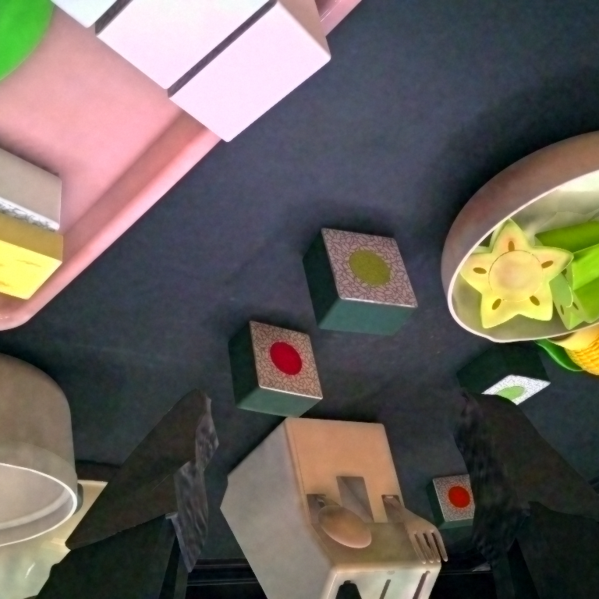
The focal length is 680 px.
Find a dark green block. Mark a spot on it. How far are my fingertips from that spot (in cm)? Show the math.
Where the fingertips would meet: at (335, 412), depth ≈ 12.8 cm
Dark green block: at (339, 283), depth ≈ 26.2 cm
Forward = object depth − fingertip depth = 26.2 − 12.8 = 13.4 cm
Right of the fingertips ≈ 0.8 cm
Down from the fingertips ≈ -2.7 cm
Total distance = √(forward² + right² + down²) = √(13.4² + 0.8² + (-2.7)²) = 13.7 cm
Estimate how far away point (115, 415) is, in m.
0.381
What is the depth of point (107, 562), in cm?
9.4
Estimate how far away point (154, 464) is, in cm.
10.7
